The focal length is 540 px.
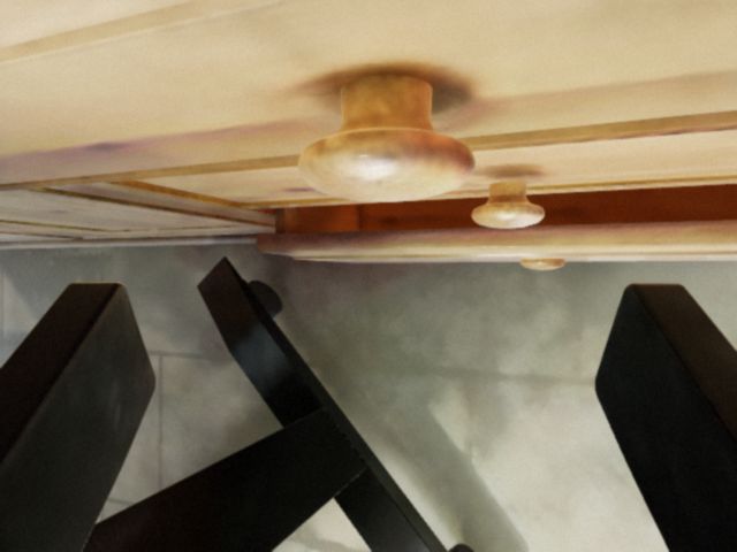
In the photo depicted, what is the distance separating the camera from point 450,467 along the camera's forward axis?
0.836 meters

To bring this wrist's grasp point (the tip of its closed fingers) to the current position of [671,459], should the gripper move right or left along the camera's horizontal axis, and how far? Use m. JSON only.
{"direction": "right", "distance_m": 0.035}

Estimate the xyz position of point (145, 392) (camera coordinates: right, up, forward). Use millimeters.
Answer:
(-34, -18, 82)

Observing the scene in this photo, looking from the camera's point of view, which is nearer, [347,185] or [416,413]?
[347,185]

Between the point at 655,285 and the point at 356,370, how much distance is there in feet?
2.754

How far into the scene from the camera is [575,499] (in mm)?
769

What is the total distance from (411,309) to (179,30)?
0.774 m

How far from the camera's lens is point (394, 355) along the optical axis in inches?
34.28

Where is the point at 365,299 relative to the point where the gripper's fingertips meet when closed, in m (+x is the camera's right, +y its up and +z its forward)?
(-0.006, -0.034, 0.802)

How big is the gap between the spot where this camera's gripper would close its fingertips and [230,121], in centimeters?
9.6

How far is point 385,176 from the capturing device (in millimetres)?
114

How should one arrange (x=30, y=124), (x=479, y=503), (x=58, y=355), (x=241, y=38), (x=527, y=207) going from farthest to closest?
1. (x=479, y=503)
2. (x=527, y=207)
3. (x=30, y=124)
4. (x=241, y=38)
5. (x=58, y=355)

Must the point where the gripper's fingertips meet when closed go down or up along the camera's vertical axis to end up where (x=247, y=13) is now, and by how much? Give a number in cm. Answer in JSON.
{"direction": "up", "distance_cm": 5.0}

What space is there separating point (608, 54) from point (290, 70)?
67 millimetres

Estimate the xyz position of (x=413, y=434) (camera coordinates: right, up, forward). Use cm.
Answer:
(7.2, -25.1, 85.9)

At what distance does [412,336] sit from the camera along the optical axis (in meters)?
0.859

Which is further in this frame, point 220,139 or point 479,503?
point 479,503

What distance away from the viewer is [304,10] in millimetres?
92

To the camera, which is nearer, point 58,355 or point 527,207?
point 58,355

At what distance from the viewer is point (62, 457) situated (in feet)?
0.198

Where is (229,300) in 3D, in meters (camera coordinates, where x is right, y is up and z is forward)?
(-0.214, -0.038, 0.835)

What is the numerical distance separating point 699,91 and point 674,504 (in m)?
0.111

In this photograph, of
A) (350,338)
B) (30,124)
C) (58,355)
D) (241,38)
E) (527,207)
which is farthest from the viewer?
(350,338)

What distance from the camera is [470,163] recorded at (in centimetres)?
12.1

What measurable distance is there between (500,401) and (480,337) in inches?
3.92

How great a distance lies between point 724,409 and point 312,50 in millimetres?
92

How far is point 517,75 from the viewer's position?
4.82 inches
